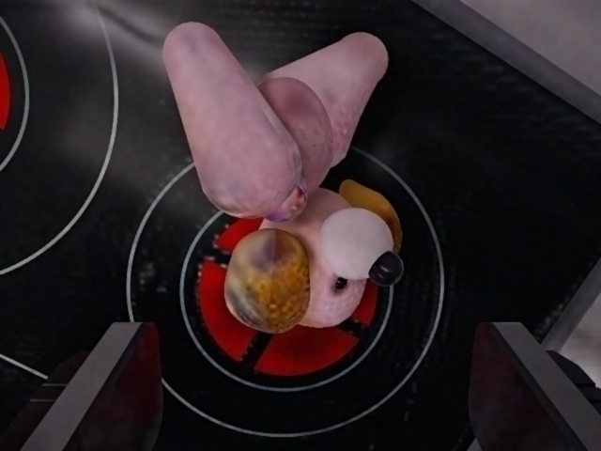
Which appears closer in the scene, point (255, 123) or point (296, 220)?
point (255, 123)

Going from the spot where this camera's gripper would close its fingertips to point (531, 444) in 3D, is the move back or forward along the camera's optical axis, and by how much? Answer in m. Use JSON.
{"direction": "back", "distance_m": 0.024}

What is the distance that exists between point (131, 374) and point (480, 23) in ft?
0.41

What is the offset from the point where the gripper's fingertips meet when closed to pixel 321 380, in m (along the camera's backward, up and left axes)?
(-0.067, -0.019, -0.004)

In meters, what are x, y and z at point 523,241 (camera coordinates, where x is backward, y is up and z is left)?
(-0.163, -0.005, -0.065)

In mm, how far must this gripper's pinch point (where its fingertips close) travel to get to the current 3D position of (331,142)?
53

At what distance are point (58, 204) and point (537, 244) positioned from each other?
13.6cm

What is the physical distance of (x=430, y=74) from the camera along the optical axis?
15.2 cm

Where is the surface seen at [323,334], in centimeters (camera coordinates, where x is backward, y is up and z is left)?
(-16.6, -3.2, -0.7)

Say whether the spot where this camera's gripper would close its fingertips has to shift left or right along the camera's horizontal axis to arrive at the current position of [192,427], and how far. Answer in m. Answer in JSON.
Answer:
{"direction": "left", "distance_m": 0.036}

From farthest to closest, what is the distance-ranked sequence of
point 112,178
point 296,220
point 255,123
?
point 112,178 > point 296,220 > point 255,123

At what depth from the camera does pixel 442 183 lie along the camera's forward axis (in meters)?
0.16

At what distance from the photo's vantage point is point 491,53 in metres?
0.15

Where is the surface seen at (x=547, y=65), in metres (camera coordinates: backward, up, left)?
(-0.154, 0.044, -0.067)

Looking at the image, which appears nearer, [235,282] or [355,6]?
[235,282]

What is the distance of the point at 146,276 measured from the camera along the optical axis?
0.523ft

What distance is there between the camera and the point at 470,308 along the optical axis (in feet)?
0.55

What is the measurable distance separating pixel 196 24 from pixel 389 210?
0.210 feet

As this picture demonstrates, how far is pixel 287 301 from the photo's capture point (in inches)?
4.90

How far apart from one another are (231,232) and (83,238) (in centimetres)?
4.1

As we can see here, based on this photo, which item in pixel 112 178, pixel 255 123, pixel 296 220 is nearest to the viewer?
pixel 255 123

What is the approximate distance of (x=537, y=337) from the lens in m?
0.17

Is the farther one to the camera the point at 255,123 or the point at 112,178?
the point at 112,178

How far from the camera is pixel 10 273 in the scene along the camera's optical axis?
157mm

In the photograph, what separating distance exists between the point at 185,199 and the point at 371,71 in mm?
61

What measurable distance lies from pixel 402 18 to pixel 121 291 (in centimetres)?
10.8

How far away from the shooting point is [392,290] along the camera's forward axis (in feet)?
0.54
